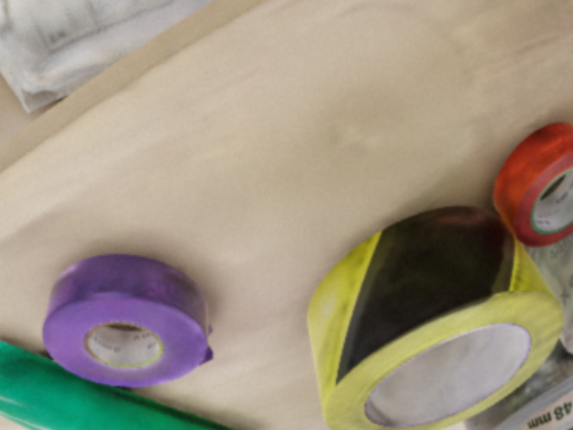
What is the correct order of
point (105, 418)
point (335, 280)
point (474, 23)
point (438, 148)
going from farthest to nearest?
point (105, 418) → point (335, 280) → point (438, 148) → point (474, 23)

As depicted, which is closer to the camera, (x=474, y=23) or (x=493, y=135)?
(x=474, y=23)

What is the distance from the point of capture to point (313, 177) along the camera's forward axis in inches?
6.71

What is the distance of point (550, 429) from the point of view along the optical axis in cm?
30.1

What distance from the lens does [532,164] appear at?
6.59 inches

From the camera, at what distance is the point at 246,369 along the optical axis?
0.810ft

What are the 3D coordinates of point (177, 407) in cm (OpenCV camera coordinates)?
(-6.3, 11.9, 26.7)

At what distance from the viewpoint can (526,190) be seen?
0.549 feet

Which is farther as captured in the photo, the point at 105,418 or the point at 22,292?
the point at 105,418

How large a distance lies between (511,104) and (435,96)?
0.04 meters

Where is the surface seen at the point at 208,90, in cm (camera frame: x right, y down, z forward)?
(-2.4, -3.9, 14.2)

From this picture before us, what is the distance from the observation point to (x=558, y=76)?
16.1 centimetres

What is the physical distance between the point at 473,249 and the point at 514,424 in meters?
0.17

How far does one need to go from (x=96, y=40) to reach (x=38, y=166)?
13.5cm

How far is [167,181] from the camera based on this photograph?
0.16 metres

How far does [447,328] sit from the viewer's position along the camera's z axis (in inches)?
6.31

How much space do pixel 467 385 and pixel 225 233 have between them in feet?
0.48
